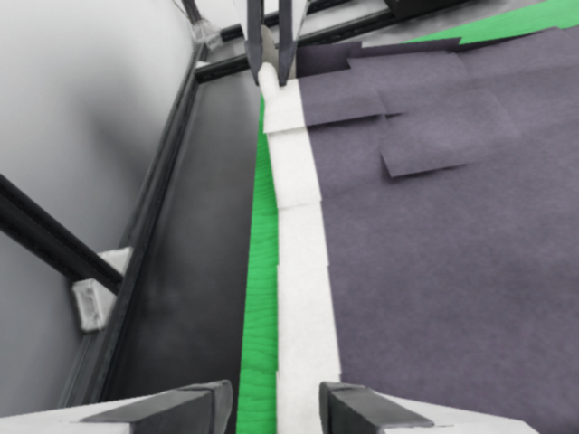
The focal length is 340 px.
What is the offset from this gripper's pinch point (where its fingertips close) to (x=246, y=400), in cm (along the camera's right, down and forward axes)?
(-1.4, 1.8, 2.6)

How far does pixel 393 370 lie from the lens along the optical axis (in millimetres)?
140

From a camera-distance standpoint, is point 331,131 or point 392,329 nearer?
point 392,329

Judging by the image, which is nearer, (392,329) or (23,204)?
(392,329)

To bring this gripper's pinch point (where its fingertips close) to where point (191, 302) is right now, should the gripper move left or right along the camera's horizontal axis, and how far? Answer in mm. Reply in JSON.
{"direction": "left", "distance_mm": 78}

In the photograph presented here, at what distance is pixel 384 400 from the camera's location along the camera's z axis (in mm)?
80

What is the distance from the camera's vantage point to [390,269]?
0.17 meters

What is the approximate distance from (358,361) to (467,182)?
0.12 metres

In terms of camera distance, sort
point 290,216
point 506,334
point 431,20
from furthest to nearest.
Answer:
point 431,20, point 290,216, point 506,334

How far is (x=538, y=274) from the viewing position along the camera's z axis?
0.15 m

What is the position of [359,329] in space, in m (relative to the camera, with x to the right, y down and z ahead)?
(0.032, 0.051, 0.155)

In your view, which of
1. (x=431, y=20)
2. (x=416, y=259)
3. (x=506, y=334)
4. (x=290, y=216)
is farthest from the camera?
(x=431, y=20)

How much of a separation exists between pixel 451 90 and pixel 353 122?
8.0 centimetres

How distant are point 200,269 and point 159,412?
252 millimetres

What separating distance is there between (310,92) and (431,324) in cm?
18.1

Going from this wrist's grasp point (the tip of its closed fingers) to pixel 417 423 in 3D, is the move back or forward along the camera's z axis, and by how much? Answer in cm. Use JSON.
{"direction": "back", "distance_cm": 6.9}

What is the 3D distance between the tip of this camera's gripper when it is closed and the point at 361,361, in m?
0.04

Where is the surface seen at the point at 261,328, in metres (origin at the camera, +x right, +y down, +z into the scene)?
(-0.014, 0.057, 0.174)

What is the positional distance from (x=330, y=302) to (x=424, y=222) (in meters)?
0.07

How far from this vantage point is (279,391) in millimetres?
147

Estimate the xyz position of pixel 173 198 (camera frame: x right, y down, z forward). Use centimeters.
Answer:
(-13.4, -2.1, 39.4)

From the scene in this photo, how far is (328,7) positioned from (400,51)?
49.2 cm

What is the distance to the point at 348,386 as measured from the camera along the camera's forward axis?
0.10m

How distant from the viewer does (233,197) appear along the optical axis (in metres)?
0.36

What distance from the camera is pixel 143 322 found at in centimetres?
28.7

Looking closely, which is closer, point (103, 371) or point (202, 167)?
point (103, 371)

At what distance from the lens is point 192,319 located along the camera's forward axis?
0.905ft
